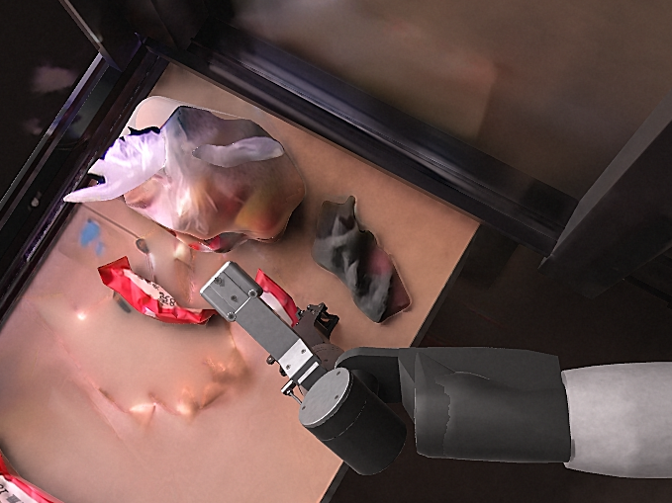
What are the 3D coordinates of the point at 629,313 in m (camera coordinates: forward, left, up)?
(1.769, -0.732, -0.157)

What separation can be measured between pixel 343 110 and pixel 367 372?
0.386 m

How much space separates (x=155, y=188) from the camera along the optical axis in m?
0.841

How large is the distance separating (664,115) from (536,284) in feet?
4.395

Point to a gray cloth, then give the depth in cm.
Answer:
(340, 234), 87.8 cm

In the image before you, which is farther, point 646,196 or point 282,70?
point 282,70

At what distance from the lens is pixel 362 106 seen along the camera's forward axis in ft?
2.873

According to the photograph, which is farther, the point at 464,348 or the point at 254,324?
the point at 254,324

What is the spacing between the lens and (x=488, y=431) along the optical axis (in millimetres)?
526

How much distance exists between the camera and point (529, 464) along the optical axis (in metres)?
1.696

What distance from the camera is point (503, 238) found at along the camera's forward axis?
1.388 m

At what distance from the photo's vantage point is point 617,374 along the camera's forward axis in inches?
20.69

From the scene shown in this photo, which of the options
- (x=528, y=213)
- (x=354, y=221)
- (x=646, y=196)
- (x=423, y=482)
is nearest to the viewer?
(x=646, y=196)

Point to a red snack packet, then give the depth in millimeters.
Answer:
(162, 306), 865 millimeters

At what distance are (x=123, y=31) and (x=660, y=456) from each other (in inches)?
30.26

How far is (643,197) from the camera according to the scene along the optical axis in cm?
56.8

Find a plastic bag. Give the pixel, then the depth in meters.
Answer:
[236, 174], 0.831 meters

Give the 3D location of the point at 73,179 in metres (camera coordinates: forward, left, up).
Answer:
(0.953, 0.352, 0.096)

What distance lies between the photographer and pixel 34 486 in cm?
83.9

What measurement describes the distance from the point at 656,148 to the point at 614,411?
0.187 m
